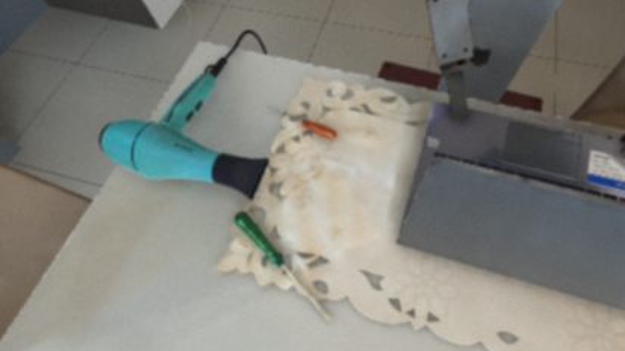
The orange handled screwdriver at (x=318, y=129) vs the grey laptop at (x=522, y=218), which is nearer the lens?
grey laptop
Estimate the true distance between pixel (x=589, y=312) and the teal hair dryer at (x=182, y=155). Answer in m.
0.610
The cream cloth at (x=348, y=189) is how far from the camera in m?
0.520
